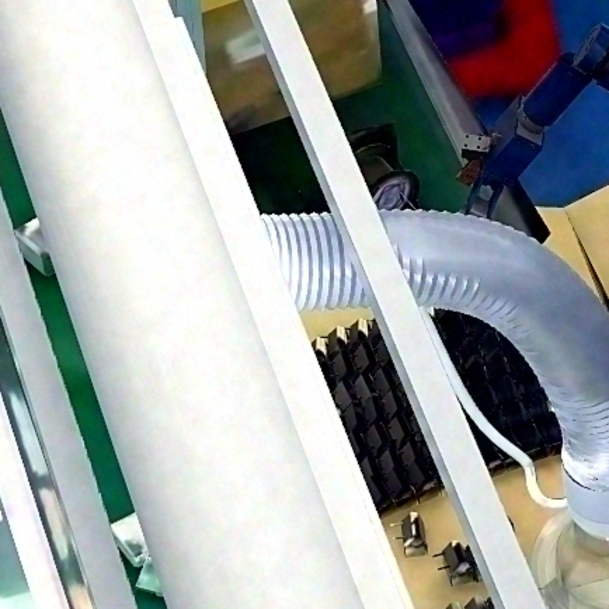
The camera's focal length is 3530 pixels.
Q1. What's the depth of the grey flexible duct located at column 519, row 293 in this frame? (Unit: meters)
A1. Around 3.84m.

Q2. How far is the spot at pixel column 531, row 118 from me, looking through this camera? (Unit: meters)
A2. Around 4.33m.

Q3. Looking at this photo, what's the depth of the spot at pixel column 567, row 291? (Unit: meters)
A3. Around 3.88m.

Q4. Depth estimate for the spot at pixel column 180, row 94, please. (Unit: meters)
A4. Around 3.80m.

Q5. What's the depth to the spot at pixel column 166, row 208? (Unit: meters)
A5. Around 3.44m.

